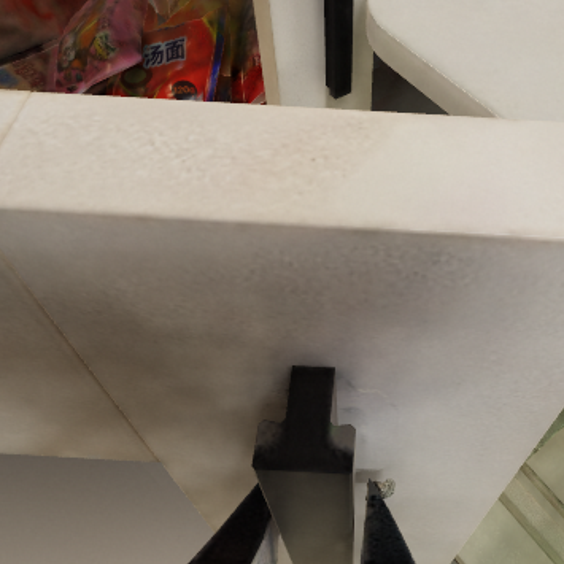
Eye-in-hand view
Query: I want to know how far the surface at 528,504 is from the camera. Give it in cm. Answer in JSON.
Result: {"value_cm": 48.4}
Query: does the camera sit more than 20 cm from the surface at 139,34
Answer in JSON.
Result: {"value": true}
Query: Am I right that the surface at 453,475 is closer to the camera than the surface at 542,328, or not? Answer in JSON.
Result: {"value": false}
